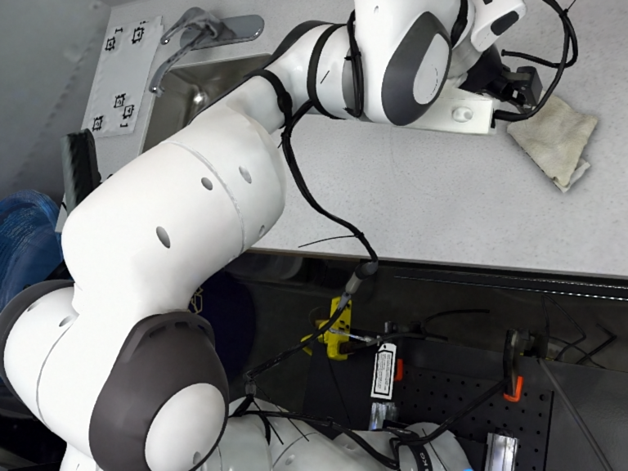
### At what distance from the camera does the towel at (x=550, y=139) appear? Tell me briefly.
The scene depth at the towel at (x=550, y=139) is 0.98 meters.

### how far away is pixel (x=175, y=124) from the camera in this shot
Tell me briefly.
The camera sees pixel (x=175, y=124) at a depth of 1.67 meters.

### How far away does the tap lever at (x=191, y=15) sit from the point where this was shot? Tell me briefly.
The depth of the tap lever at (x=191, y=15) is 1.41 meters.

